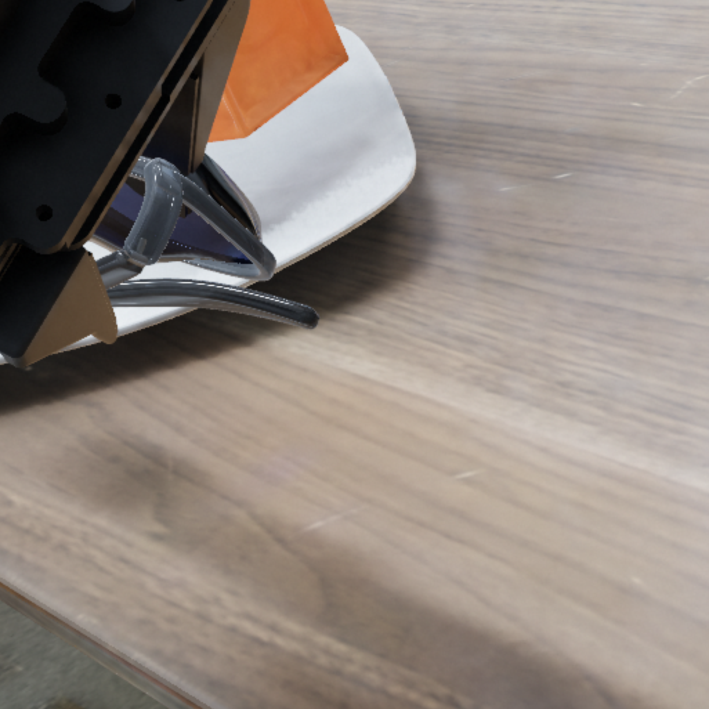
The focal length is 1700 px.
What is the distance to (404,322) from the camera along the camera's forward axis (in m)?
0.482

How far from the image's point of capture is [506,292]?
0.482 m

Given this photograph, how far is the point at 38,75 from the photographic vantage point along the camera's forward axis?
0.245 meters

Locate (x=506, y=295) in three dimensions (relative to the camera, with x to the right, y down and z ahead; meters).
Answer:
(0.043, -0.017, 0.481)

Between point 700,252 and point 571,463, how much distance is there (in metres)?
0.102

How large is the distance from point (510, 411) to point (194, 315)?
132 mm

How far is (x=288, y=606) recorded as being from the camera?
0.380 meters

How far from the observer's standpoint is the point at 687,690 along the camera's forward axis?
1.063ft

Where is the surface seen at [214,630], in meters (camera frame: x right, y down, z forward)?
(-0.031, 0.061, 0.379)

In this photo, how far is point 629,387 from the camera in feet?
1.384

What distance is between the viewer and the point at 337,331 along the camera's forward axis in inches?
19.21

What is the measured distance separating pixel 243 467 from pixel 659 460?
108 millimetres

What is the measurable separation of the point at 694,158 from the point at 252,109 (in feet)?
0.453

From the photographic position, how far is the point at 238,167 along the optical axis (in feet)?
1.983
